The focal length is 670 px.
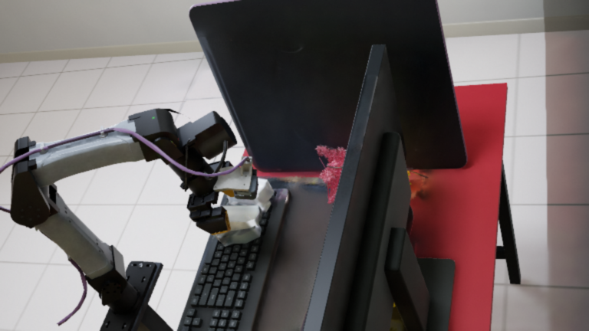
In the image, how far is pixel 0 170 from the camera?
108.8 cm

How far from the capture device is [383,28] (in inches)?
48.32

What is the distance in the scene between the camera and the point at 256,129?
147.4 centimetres

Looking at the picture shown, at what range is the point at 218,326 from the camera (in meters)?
1.30

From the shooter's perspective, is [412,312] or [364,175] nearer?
[364,175]

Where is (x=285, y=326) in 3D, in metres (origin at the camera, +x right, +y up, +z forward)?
(-0.017, -0.307, 1.274)

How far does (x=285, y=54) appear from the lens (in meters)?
1.33

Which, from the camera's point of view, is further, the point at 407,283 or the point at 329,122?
the point at 329,122

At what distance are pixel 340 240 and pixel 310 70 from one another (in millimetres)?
528

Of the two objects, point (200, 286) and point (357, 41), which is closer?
point (357, 41)

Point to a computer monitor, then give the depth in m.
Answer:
[378, 177], 1.061 m

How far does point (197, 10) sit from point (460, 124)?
1.852ft

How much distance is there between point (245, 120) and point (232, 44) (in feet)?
0.62

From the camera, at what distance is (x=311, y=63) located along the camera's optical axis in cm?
132.3

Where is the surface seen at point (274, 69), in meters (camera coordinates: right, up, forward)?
(-0.040, 0.195, 1.357)

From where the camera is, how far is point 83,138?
3.642ft

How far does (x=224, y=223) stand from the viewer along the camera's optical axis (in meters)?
1.24

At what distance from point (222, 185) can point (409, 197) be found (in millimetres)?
343
